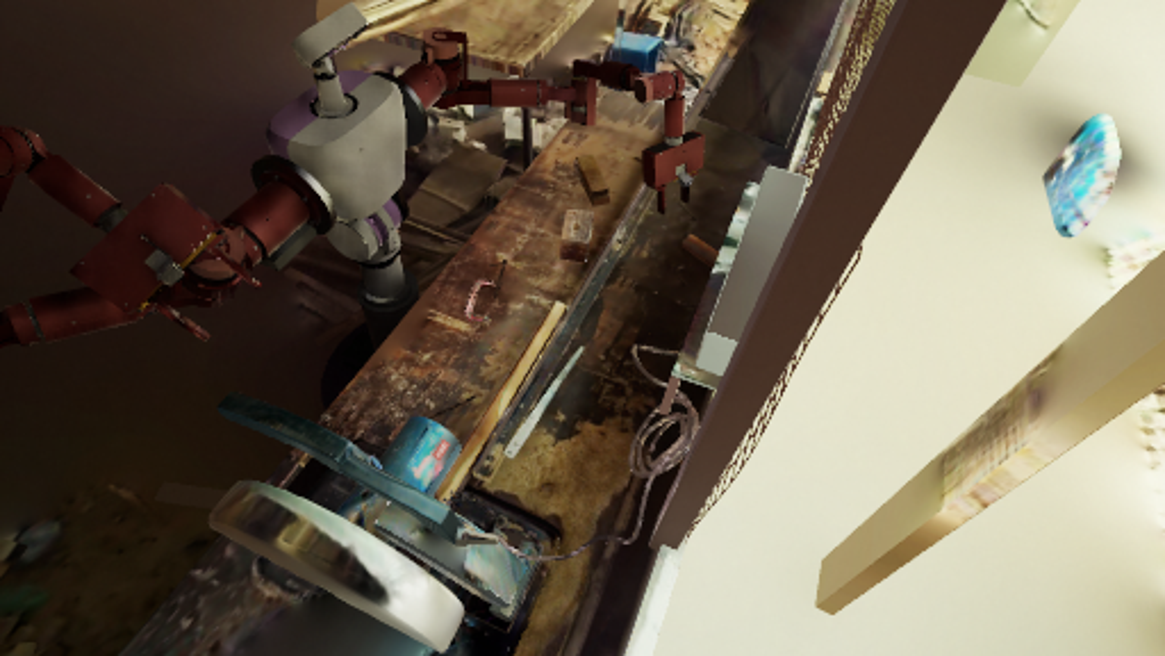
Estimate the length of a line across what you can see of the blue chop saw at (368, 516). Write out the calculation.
True size ≈ 27.2 cm
Edges: (329, 591), (422, 417)
Size in pixels = sqrt((422 - 329)^2 + (591 - 417)^2) = 197 px
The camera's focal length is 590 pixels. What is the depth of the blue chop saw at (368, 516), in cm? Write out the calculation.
Depth = focal length * true size / size in pixels = 590 * 27.2 / 197 = 81.5 cm
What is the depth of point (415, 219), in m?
2.612
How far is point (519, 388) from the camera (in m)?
1.232
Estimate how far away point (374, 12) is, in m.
2.332
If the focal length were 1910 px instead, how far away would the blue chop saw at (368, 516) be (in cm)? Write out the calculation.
Depth = focal length * true size / size in pixels = 1910 * 27.2 / 197 = 263.7 cm
